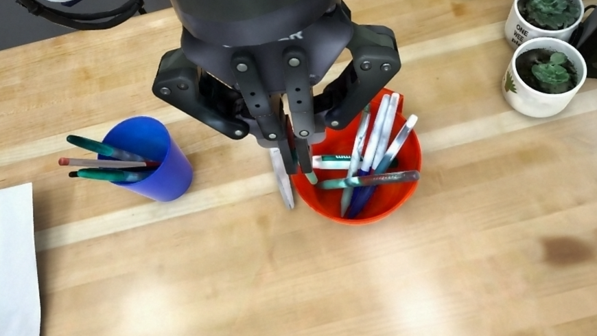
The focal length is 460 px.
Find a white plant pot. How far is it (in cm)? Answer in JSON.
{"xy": [545, 62], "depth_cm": 55.1}
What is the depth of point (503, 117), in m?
0.57
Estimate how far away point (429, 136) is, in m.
0.57
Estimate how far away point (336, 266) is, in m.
0.51
